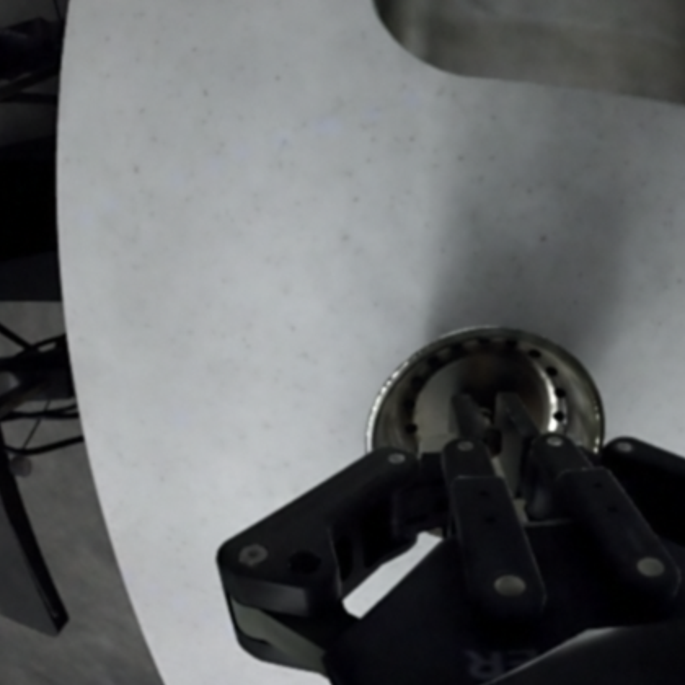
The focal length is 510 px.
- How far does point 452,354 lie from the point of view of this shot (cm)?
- ~16.9cm.
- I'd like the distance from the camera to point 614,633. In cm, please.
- ~4.0cm.
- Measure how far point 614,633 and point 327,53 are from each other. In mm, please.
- ~205mm.
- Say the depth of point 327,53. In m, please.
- ~0.180m.
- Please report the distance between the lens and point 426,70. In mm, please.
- ~177mm.
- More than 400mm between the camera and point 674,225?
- No.
